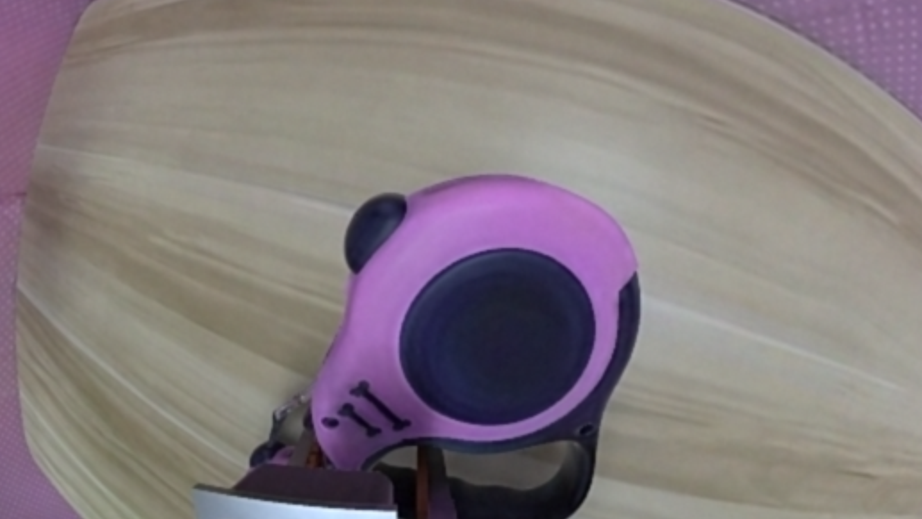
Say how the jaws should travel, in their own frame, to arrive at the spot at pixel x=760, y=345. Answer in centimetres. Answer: Right: 18.8 centimetres, up: 1.7 centimetres, forward: 2.2 centimetres.
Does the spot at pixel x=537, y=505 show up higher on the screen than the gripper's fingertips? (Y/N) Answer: N.
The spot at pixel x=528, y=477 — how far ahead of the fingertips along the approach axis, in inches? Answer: Roughly 1.2 inches.
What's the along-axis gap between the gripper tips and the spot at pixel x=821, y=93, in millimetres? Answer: Roughly 48 millimetres.
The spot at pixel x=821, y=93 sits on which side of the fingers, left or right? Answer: Right.
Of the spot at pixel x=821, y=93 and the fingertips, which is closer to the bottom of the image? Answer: The fingertips.
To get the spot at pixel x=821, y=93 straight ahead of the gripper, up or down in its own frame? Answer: Up.
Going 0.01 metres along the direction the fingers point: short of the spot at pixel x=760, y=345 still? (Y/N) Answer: Y.
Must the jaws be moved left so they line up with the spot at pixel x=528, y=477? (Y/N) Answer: N.
